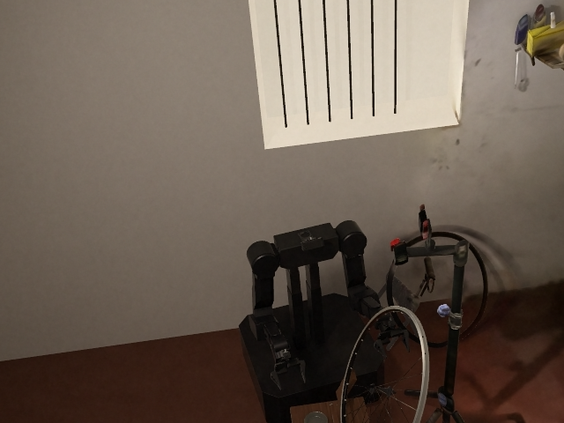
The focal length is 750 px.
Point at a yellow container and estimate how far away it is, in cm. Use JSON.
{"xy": [545, 36], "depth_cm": 314.3}
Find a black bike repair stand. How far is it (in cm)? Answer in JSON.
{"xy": [454, 330], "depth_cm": 294.0}
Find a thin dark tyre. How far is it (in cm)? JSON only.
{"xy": [476, 322], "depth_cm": 397.4}
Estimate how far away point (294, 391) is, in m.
3.434
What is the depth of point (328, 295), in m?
3.976
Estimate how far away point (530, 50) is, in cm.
318.5
